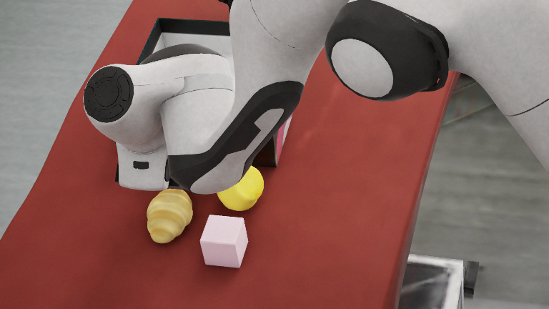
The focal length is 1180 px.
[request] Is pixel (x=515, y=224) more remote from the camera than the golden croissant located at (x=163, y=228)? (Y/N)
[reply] Y
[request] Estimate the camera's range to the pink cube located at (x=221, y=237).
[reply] About 1.60 m.
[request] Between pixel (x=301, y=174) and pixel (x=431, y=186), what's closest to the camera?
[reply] Pixel (x=301, y=174) is nearer.
